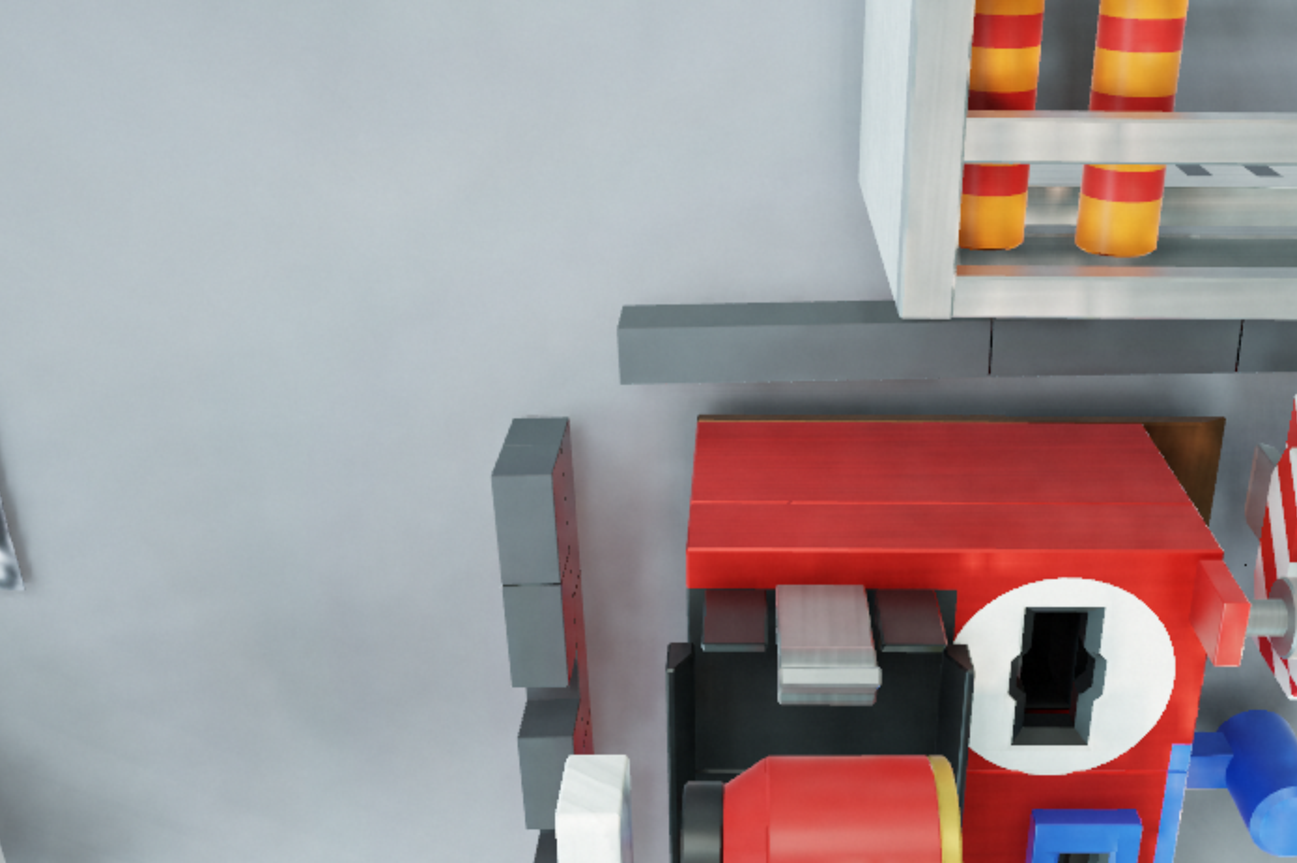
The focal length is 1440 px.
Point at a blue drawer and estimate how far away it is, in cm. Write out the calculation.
Location: (1277, 778)
Opposite edges: (1220, 726), (1296, 855)
Size in the image = √((1296 − 1220)² + (855 − 726)²) = 150 px
True size ≈ 2.1 cm
Depth = focal length × true size / size in the image = 1440 × 2.1 / 150 = 20.2 cm
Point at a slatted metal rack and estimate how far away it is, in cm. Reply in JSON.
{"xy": [1262, 245], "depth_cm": 14.6}
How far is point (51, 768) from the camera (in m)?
0.22
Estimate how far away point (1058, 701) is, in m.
0.18
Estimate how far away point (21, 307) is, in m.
0.19
